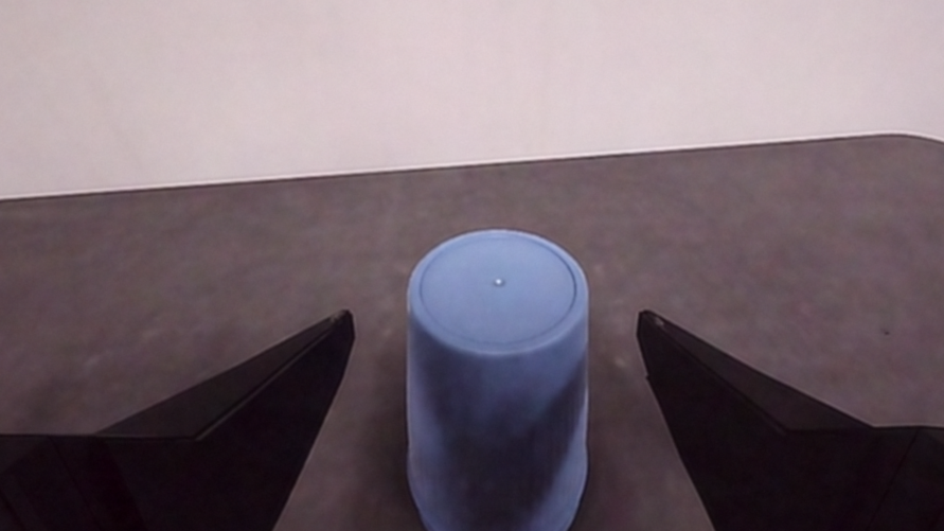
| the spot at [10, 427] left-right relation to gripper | left |
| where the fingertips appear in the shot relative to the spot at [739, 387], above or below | above |
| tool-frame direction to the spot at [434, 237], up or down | down |
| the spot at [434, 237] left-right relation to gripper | left |
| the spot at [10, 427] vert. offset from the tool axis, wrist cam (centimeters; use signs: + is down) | 10.4 |
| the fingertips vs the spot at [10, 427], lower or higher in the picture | higher |
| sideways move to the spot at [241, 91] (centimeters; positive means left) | 24.4 |
